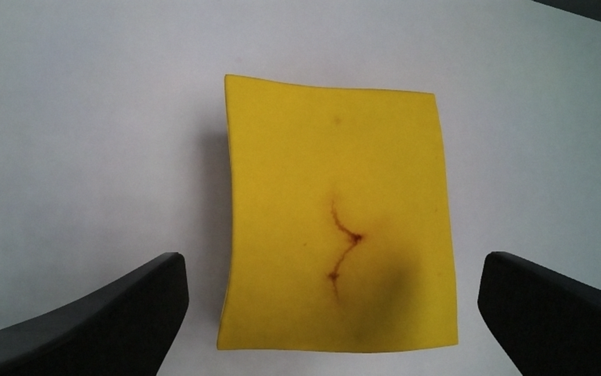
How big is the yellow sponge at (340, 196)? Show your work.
Real size ~ 11.4 cm
Edges: (337, 352), (343, 88)
Size in the image = sqrt((343 - 337)**2 + (352 - 88)**2) = 264 px
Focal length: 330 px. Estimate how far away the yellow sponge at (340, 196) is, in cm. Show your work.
Distance from the camera = focal length * real size / size in the image = 330 * 11.4 / 264 = 14.2 cm
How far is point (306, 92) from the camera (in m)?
0.15
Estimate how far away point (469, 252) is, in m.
0.22
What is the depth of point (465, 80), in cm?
24.4
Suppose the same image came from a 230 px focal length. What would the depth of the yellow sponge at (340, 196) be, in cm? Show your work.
Distance from the camera = focal length * real size / size in the image = 230 * 11.4 / 264 = 9.9 cm
